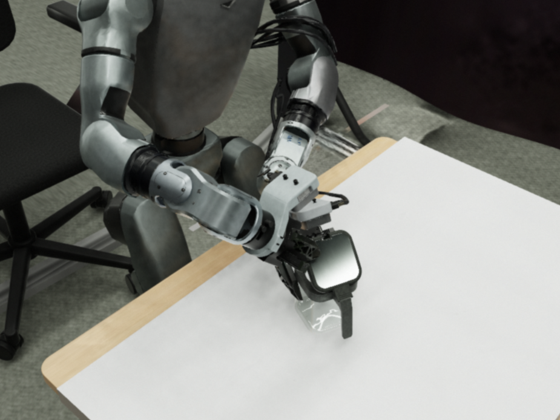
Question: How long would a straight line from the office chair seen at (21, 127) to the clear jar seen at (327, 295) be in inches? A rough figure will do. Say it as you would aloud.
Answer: forty-four inches

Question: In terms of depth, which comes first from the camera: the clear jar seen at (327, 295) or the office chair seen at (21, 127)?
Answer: the clear jar

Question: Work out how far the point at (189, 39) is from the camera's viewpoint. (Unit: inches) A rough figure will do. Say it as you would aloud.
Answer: thirty-nine inches

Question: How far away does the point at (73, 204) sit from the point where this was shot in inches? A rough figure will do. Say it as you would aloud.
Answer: eighty-four inches

